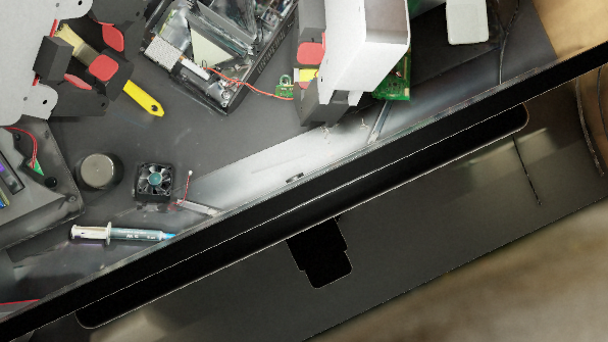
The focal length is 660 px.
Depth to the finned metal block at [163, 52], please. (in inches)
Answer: Maybe 36 in.
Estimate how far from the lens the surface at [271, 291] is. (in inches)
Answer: Approximately 38 in.
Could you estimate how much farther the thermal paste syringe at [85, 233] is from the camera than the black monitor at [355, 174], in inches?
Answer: 19 in, approximately.
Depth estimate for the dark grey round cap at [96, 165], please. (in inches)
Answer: That's 36 in.
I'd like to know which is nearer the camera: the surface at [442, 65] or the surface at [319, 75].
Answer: The surface at [319, 75].
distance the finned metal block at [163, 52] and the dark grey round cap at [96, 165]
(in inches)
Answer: About 7 in apart.
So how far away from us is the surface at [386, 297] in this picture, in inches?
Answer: That's 38 in.
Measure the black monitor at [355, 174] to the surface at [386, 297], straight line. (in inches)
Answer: Roughly 22 in.
